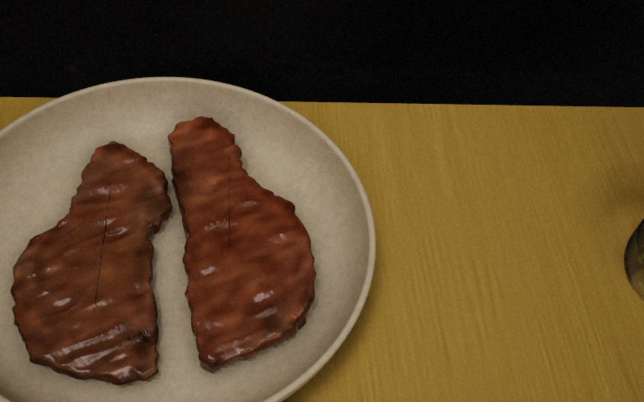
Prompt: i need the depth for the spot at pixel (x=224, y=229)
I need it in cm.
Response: Roughly 36.8 cm.

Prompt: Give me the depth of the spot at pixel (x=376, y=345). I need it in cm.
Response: Roughly 35.7 cm.

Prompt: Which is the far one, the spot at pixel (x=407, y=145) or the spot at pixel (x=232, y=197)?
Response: The spot at pixel (x=407, y=145).

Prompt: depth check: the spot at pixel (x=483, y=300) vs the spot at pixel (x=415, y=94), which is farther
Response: The spot at pixel (x=415, y=94).

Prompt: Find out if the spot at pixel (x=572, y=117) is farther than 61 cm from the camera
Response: Nope.

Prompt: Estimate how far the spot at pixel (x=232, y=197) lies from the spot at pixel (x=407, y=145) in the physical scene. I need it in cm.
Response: Roughly 12.2 cm.

